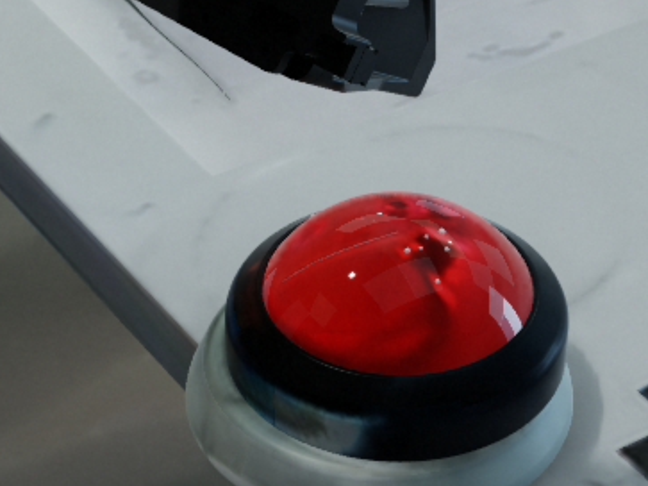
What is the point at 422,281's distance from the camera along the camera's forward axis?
2.340 ft

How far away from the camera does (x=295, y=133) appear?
2.864 feet

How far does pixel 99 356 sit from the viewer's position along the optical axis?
191.6 cm

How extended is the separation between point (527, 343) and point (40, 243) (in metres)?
1.334

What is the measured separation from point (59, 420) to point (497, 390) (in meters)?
1.176

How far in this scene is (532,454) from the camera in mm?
731

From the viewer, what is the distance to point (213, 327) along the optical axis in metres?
0.762

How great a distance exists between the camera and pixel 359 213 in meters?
0.733

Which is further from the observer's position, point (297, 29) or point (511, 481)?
point (511, 481)

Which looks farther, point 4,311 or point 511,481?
point 4,311

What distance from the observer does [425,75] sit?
2.190 feet

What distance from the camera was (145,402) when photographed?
1.875 m

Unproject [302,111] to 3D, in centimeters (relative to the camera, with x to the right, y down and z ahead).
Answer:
(-0.8, -4.6, 88.3)

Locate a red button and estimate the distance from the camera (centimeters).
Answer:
(377, 381), 70.8 centimeters

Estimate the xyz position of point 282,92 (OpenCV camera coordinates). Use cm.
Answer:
(-1.5, -5.4, 89.3)

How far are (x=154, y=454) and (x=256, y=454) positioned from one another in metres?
1.115

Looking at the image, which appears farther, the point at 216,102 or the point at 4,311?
the point at 4,311

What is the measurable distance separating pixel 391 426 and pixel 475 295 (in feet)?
0.149
